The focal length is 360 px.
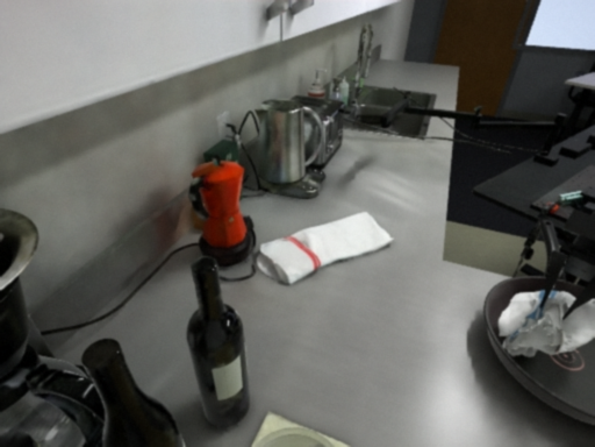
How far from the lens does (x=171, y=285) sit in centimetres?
78.8

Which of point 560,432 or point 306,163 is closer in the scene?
point 560,432

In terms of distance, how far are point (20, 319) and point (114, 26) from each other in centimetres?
31.4

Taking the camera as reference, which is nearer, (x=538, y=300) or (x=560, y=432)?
(x=560, y=432)

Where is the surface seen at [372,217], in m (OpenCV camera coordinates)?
(0.217, -0.019, 1.033)

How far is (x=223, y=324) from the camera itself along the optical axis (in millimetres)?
441

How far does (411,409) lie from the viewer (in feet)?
1.894

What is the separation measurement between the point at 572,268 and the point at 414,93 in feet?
5.856

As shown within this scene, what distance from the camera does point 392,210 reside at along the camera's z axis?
3.499 ft

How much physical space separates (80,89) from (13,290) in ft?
0.786

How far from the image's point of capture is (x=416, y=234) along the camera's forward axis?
3.178 feet

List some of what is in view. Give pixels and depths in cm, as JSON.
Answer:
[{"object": "orange-red moka pot", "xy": [224, 189], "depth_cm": 74.2}, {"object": "steel kettle", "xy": [286, 151], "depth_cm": 105.8}, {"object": "wine bottle", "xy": [117, 384], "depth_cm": 32.3}, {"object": "white towel", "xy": [330, 247], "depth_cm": 89.2}]

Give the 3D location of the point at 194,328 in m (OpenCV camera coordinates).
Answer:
(-0.127, 0.130, 0.439)

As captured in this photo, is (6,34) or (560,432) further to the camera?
(560,432)

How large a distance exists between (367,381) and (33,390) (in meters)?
0.477

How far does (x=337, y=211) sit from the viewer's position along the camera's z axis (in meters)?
1.054

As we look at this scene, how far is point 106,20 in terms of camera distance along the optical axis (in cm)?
24.0

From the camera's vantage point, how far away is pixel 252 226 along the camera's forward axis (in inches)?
37.62
